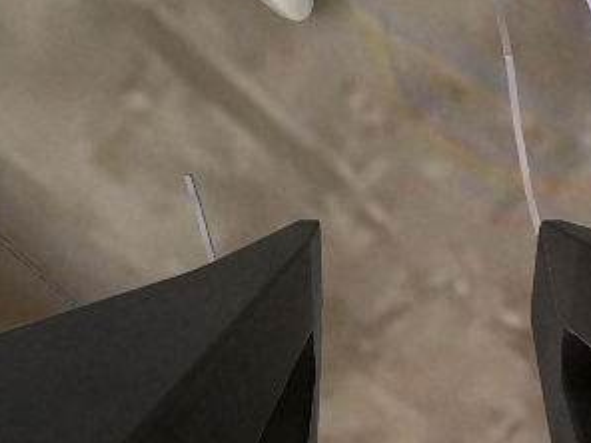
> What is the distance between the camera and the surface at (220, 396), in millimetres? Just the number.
42
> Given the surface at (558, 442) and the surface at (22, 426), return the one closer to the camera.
surface at (22, 426)
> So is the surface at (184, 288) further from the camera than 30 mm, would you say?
Yes
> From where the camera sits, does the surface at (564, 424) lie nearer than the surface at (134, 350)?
No
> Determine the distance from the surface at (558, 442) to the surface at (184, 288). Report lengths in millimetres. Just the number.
50
